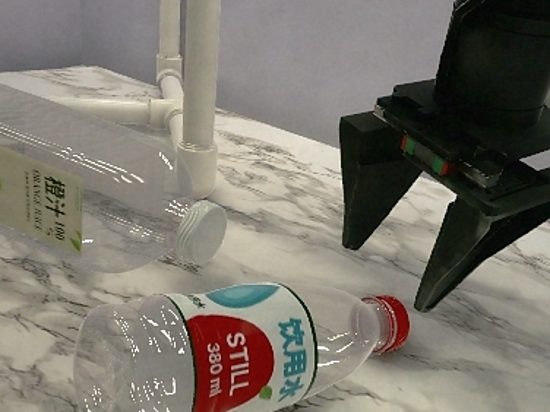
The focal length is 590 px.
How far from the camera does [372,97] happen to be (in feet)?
2.233

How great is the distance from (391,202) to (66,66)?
2.494 ft

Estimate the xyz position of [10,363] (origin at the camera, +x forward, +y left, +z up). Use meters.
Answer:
(0.311, 0.129, -0.078)

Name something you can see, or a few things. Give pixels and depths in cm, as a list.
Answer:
- red bottle cap [401, 327]: 32.6 cm
- large clear bottle [12, 173]: 38.6 cm

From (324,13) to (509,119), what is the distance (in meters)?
0.460

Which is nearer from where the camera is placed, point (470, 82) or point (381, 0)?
point (470, 82)

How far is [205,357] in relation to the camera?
23.5 cm

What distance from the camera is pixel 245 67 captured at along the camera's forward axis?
785 mm

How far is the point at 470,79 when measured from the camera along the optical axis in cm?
27.0

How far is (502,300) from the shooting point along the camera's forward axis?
1.347 feet

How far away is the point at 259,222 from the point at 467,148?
24.6 centimetres

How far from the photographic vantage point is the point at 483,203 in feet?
0.827

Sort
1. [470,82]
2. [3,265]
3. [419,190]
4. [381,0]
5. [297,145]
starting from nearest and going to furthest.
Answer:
[470,82] < [3,265] < [419,190] < [381,0] < [297,145]

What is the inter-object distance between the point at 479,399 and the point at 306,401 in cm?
9.5

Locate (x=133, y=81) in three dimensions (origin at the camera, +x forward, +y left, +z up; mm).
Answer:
(887, 202, 181)

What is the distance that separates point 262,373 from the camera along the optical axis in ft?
0.823

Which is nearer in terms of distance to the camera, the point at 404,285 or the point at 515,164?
the point at 515,164

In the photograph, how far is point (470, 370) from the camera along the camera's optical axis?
0.334m
